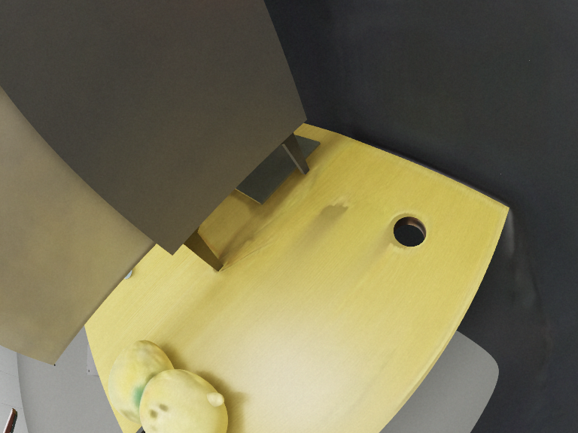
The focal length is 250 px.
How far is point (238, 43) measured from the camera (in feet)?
0.888

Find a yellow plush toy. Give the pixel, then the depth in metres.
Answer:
(147, 366), 0.291 metres

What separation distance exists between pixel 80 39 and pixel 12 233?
0.234m

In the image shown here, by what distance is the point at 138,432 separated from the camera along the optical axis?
0.272m

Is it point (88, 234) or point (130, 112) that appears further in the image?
point (88, 234)

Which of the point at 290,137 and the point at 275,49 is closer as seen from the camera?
the point at 275,49

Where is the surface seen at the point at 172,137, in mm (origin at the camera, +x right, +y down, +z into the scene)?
(-138, -94, 270)

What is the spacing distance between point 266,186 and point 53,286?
0.434 meters

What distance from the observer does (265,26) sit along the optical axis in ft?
0.927

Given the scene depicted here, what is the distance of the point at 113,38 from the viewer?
0.166 m

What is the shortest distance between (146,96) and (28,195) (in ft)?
0.595

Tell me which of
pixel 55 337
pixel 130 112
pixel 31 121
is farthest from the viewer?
pixel 55 337

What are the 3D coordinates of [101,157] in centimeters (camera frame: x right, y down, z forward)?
(-20.0, -6.3, 21.5)

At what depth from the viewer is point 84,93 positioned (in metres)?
0.172

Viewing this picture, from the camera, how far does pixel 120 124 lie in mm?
217

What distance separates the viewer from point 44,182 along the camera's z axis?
7.44 inches

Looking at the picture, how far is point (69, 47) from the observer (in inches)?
5.40

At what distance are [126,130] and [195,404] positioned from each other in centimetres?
34.0
